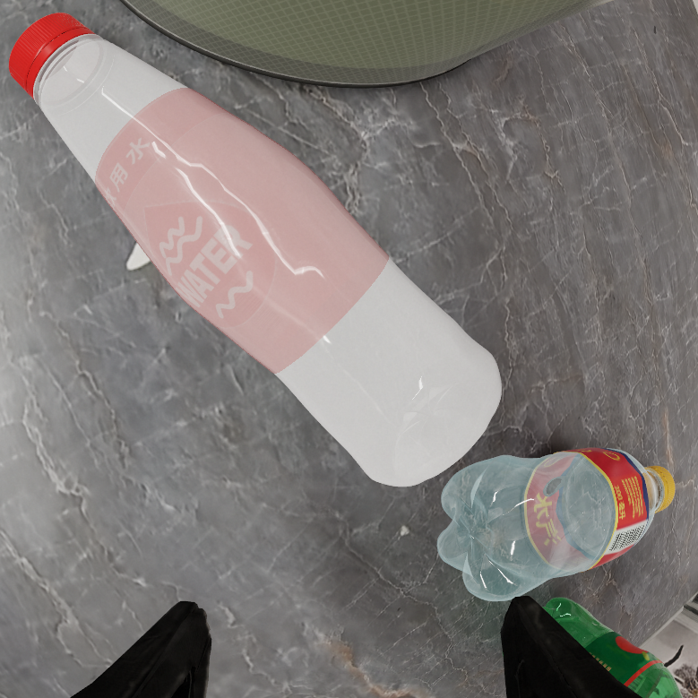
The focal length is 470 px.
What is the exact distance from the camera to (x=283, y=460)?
180mm

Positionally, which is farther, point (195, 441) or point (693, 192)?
point (693, 192)

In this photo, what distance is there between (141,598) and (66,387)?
0.309ft

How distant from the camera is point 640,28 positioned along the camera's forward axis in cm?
23.8

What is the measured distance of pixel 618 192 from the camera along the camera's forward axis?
0.23m

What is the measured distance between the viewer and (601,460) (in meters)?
0.20

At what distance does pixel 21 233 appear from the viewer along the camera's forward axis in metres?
0.13

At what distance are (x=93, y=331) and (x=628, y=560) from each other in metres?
0.38

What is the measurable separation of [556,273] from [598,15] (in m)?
0.19

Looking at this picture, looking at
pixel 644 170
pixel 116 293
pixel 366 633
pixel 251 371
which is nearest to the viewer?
pixel 116 293

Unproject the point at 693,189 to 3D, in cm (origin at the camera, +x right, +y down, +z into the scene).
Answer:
(25.7, -12.4, 27.0)

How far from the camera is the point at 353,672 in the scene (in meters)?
0.21

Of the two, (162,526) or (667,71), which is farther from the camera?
(667,71)

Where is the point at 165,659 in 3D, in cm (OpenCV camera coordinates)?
(-3.2, 5.3, 6.3)

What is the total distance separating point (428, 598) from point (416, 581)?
0.055 feet

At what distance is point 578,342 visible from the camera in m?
0.23

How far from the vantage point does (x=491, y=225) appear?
0.20 metres

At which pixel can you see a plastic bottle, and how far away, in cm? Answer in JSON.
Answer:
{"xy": [265, 274], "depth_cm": 11.5}
